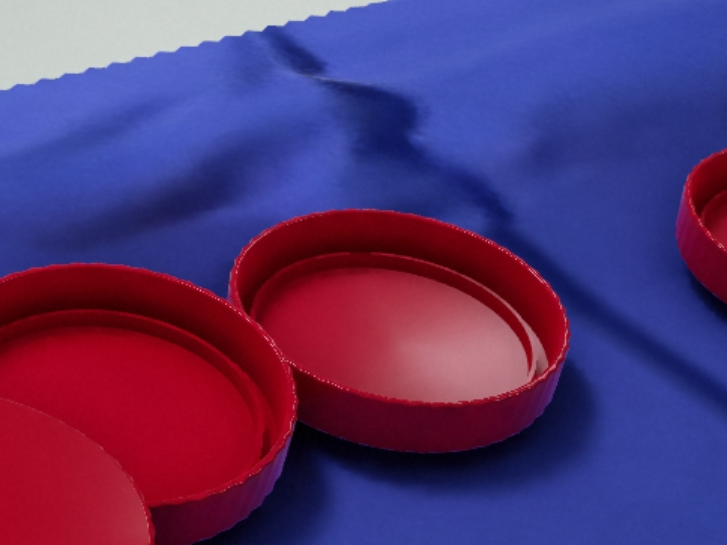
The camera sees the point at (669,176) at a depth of 420 mm.
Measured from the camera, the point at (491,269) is 373 mm away.
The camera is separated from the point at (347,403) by 332 mm.
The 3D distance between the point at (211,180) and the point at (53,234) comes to 33 mm.
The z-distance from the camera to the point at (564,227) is 400 mm.
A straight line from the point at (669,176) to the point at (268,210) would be 81 mm long.
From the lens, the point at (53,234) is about 365 mm away.
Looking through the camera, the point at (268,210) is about 383 mm away.
